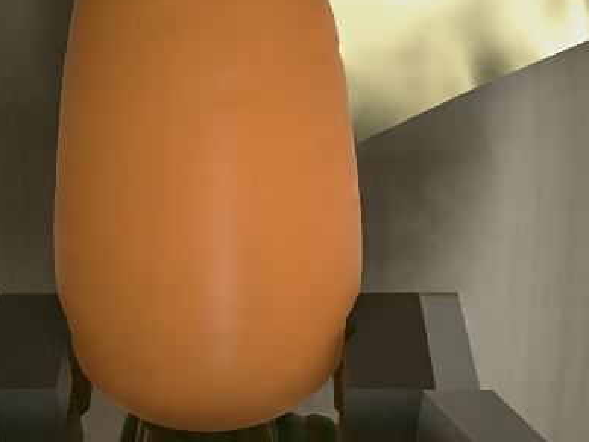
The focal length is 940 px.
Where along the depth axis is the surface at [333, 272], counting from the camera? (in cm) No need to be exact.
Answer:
Somewhere near 11 centimetres.
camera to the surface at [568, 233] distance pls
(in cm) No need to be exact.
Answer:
I'd say 27 centimetres.
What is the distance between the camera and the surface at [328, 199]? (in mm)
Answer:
That's 104 millimetres.
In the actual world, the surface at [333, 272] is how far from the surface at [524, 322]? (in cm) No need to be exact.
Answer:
Looks like 18 centimetres.
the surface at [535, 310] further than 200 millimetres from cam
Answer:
Yes.
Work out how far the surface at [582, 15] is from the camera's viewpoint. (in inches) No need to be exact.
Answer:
Approximately 10 inches.
